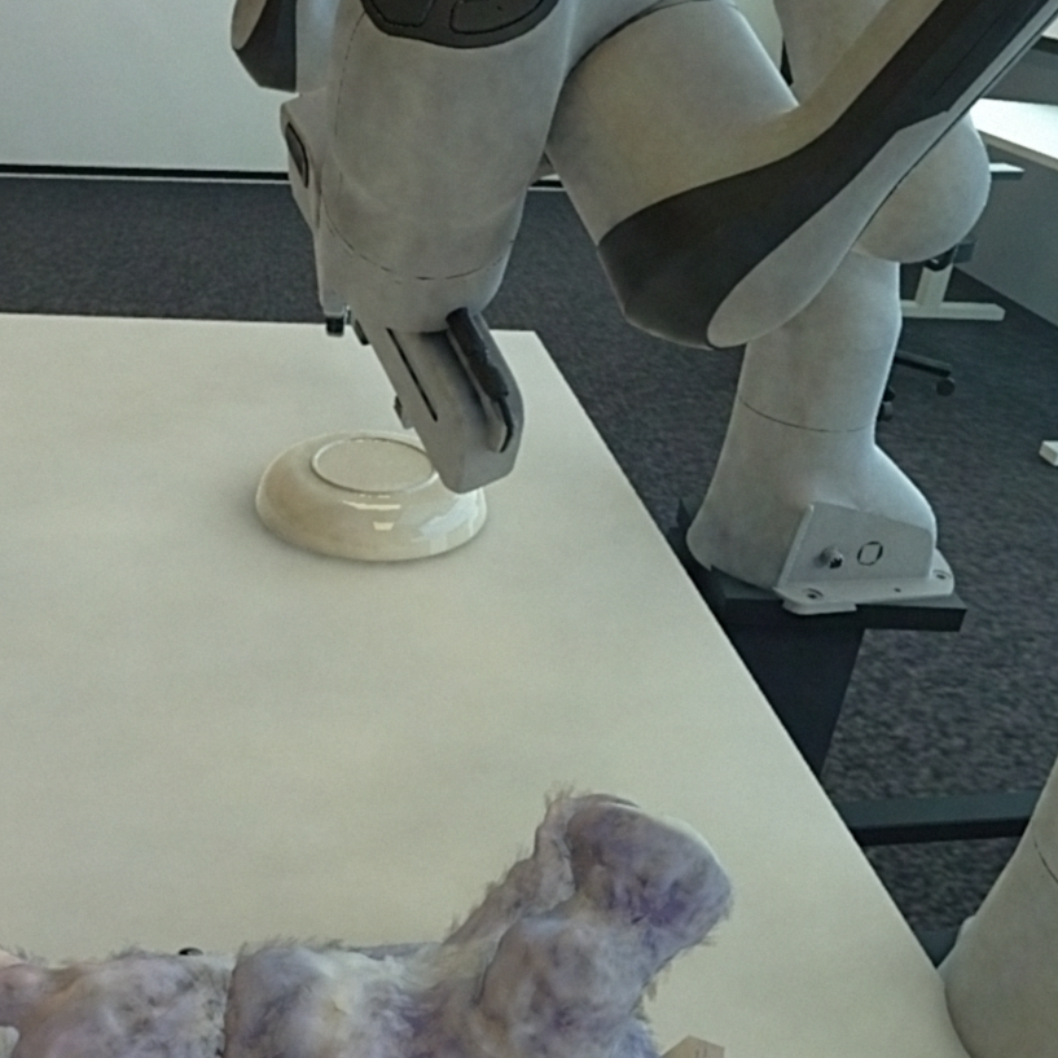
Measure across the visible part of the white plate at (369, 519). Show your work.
True span ≈ 17.3 cm
Edge pixels: (259, 488), (485, 503)
Apparent span = √((485 - 259)² + (503 - 488)²) = 226 px
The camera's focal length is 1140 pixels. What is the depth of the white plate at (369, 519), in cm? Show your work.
Depth = focal length · true span / apparent span = 1140 · 17.3 / 226 = 87.3 cm
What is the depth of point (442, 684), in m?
0.714
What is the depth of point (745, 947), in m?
0.557
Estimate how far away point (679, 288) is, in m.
0.428
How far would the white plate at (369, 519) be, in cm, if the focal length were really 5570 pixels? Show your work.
Depth = focal length · true span / apparent span = 5570 · 17.3 / 226 = 426.4 cm
